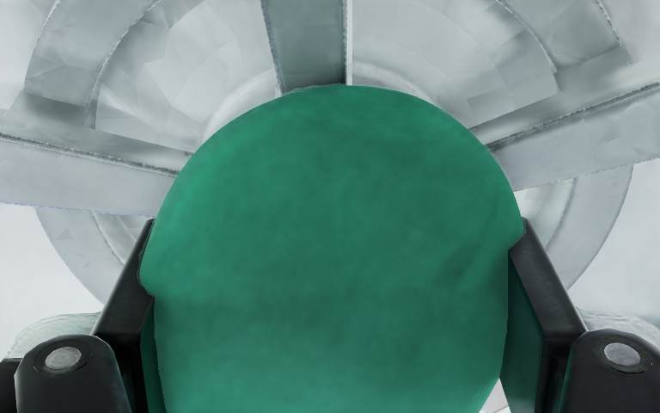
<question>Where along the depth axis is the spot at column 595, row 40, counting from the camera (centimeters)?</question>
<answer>14.9</answer>
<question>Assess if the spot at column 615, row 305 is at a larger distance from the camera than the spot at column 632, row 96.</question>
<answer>yes</answer>
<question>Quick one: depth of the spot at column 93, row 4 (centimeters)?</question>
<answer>14.4</answer>
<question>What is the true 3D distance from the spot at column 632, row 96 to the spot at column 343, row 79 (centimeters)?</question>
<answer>5.2</answer>
